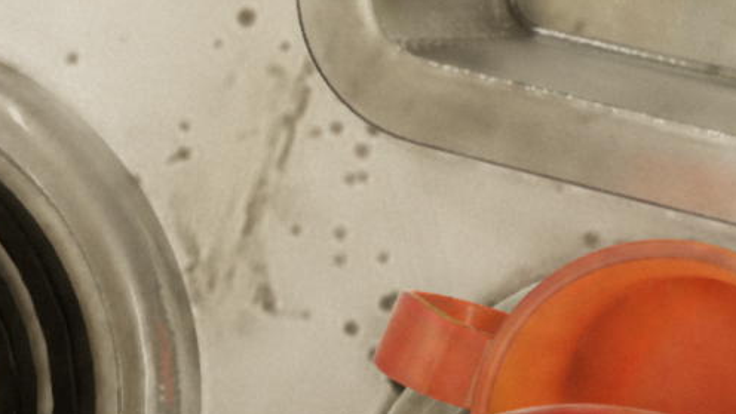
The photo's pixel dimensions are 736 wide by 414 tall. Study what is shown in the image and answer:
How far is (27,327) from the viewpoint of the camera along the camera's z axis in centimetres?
31.5

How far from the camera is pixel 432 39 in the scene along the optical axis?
1.028 ft

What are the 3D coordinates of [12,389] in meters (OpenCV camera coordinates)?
(-0.064, 0.033, 0.304)

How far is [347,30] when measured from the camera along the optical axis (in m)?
0.299

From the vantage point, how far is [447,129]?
0.295 meters

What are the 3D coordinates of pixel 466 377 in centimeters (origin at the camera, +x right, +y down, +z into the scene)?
(1.4, 2.5, 24.1)

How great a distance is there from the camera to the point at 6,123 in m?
0.308

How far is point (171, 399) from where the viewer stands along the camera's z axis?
30.5 centimetres

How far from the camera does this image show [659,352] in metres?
0.265

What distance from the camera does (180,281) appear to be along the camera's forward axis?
0.312 metres

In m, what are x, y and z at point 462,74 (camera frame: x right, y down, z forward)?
(0.017, -0.023, 0.293)

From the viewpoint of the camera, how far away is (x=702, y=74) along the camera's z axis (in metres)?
0.346
